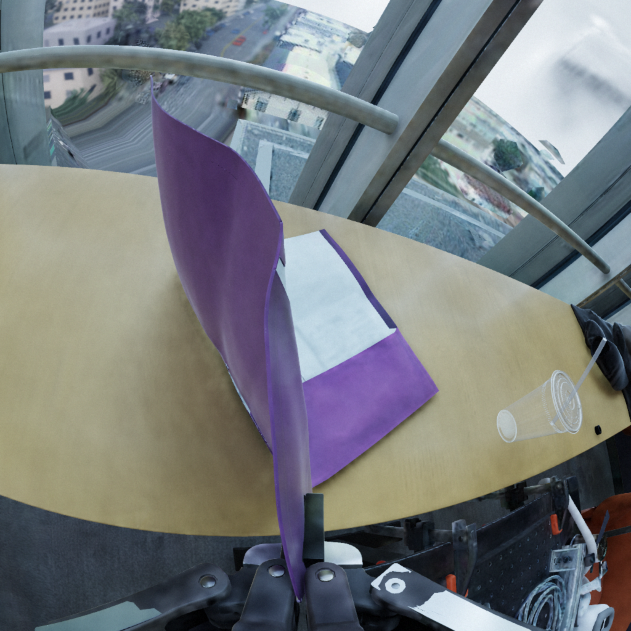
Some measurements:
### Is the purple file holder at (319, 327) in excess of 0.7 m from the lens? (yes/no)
no

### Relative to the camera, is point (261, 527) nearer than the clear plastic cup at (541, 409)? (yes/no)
yes

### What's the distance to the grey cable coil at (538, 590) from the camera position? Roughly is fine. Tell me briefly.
About 0.26 m.

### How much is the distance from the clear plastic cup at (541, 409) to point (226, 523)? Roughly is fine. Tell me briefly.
Looks like 0.41 m.

